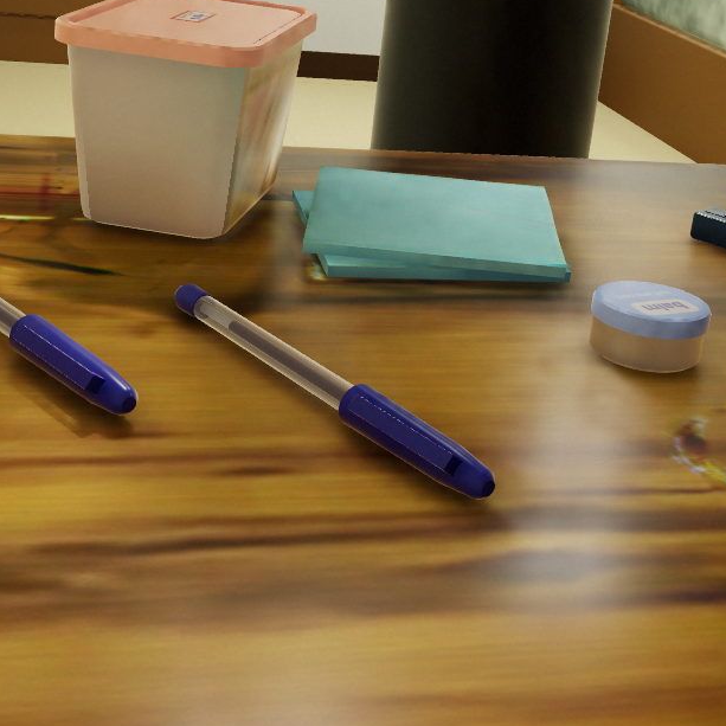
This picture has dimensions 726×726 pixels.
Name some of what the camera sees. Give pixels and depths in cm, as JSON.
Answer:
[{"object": "round balm tin", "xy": [599, 339], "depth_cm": 45.7}]

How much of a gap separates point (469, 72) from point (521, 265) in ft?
1.462

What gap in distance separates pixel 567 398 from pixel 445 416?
0.043m

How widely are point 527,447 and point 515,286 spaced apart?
0.438ft

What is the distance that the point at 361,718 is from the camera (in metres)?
0.277

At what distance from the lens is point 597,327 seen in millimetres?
458

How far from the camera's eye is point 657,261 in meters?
0.561

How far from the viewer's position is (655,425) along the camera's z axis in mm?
414

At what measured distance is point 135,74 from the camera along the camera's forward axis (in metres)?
0.502

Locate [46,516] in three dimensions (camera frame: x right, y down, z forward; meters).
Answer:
(-0.072, 0.035, 0.335)

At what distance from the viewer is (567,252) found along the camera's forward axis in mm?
559

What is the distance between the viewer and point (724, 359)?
0.468m

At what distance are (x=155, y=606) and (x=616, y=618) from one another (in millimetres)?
99

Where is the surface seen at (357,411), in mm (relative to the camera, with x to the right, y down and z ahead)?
(-1, 13, 380)

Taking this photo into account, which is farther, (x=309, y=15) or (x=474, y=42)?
(x=474, y=42)

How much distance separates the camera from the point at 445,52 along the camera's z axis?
3.048 feet

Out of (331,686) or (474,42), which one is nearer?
(331,686)
